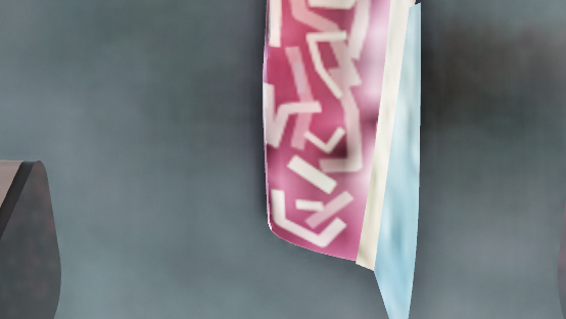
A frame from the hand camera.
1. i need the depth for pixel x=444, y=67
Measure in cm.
17.4cm
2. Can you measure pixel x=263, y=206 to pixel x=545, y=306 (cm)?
5.3cm
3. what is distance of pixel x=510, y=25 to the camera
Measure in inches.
6.7in
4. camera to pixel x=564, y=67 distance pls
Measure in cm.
17.3cm
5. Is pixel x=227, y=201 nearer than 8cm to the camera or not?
No
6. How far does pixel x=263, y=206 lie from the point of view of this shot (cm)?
18.7cm
